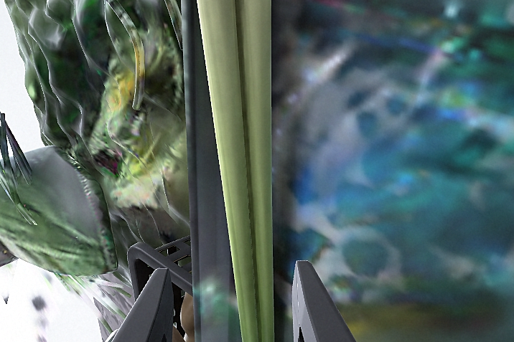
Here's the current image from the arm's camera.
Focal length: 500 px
the spot at x=317, y=236 distance (gripper tips): 4 inches
end effector approach offset of the spot at x=353, y=149: 3 inches
